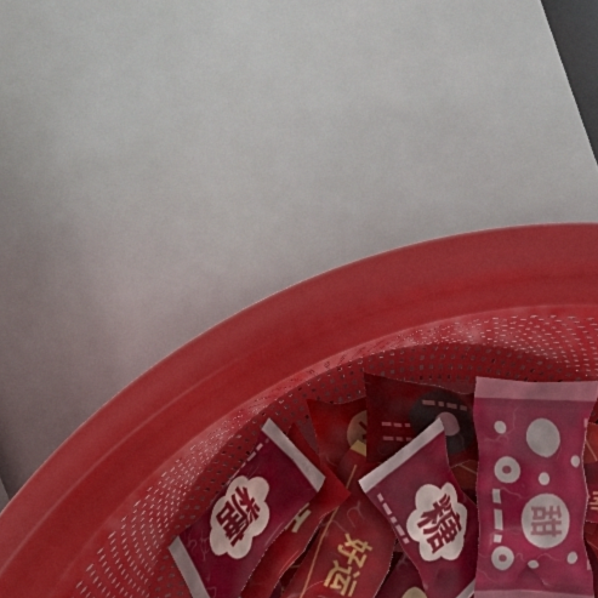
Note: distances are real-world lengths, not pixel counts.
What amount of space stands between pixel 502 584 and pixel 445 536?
0.029 m

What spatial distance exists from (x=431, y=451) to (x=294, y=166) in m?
0.149

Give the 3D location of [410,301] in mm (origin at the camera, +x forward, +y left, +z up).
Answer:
(100, -27, -1)

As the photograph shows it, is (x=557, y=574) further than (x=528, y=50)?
No

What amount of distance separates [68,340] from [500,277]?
0.656 ft

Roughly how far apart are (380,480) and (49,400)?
0.166 m

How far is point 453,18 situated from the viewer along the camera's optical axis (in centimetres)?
21.5

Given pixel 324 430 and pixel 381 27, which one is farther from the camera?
pixel 381 27

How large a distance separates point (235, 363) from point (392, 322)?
0.039 meters

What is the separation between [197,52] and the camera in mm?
213

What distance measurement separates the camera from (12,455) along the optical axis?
210 mm

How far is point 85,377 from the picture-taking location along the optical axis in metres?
0.211

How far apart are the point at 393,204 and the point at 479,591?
0.579ft

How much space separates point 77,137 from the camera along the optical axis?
0.212 m

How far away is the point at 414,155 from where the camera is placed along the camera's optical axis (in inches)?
8.43

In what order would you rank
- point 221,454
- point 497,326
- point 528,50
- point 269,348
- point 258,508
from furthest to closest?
1. point 528,50
2. point 221,454
3. point 258,508
4. point 497,326
5. point 269,348

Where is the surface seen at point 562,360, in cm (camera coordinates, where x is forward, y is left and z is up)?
(18.9, -12.2, -2.9)

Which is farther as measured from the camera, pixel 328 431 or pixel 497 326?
pixel 328 431

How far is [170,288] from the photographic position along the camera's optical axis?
212 mm

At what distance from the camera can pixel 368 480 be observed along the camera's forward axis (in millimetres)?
160

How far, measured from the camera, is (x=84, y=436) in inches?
3.78

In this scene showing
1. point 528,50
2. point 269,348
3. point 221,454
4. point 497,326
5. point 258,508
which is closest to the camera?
point 269,348

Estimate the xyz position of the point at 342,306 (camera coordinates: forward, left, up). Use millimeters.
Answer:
(96, -10, -2)
